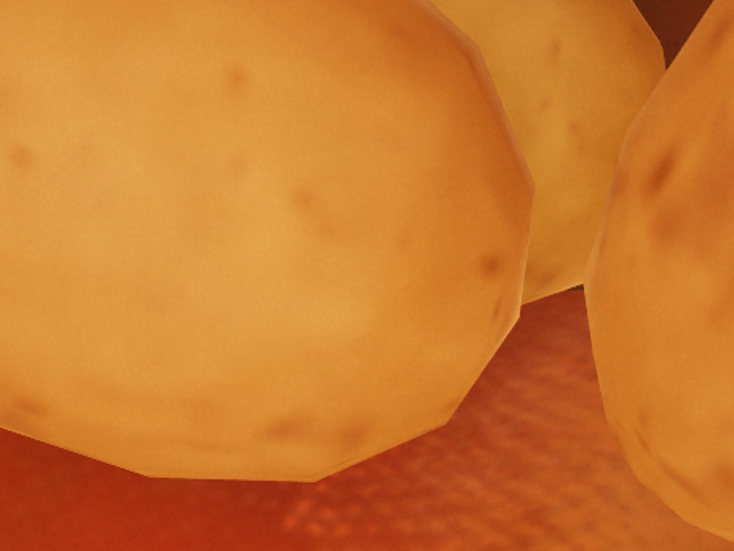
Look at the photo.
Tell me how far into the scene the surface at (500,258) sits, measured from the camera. About 9.2 cm from the camera.
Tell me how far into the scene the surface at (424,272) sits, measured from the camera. About 8.7 cm from the camera.
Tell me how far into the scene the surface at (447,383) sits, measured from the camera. About 9.3 cm from the camera.
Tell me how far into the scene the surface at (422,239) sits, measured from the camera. About 8.7 cm from the camera.
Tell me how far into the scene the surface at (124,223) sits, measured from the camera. About 8.2 cm from the camera.
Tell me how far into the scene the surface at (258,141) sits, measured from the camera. About 8.3 cm from the camera.
